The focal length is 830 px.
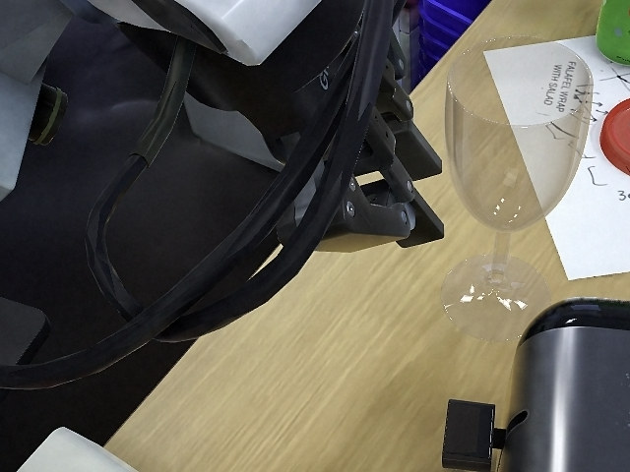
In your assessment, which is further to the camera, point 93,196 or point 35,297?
point 93,196

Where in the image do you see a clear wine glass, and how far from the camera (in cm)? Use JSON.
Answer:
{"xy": [531, 163], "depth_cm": 44.6}

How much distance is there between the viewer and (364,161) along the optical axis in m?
0.315

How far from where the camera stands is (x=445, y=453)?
376 mm

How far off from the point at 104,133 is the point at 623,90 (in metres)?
1.411

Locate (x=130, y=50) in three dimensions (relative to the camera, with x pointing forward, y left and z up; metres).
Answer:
(2.120, 0.470, 0.472)

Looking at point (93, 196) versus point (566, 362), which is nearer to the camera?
point (566, 362)

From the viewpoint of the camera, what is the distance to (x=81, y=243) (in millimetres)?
1706

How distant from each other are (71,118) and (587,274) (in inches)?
62.70

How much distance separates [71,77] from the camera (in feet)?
6.803

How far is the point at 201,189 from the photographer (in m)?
1.771

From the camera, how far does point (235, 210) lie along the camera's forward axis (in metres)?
1.719

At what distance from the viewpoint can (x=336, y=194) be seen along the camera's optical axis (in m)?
0.134

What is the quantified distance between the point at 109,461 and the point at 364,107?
1.372ft

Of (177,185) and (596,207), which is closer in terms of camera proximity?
(596,207)

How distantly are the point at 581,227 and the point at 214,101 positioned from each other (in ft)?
1.454

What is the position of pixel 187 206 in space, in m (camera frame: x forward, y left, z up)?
(1.743, 0.267, 0.063)

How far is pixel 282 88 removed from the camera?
261mm
